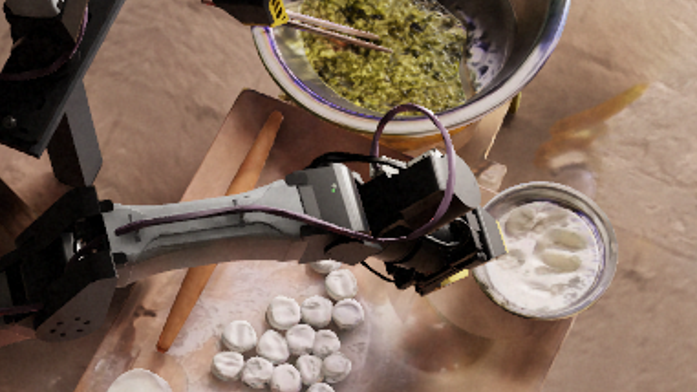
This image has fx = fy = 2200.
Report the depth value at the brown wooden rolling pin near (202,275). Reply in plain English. Around 2.21 m.
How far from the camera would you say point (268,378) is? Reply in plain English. Close to 2.18 m.
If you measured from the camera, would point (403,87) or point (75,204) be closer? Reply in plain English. I'd say point (75,204).
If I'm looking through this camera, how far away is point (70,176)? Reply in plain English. I'd estimate 2.55 m.
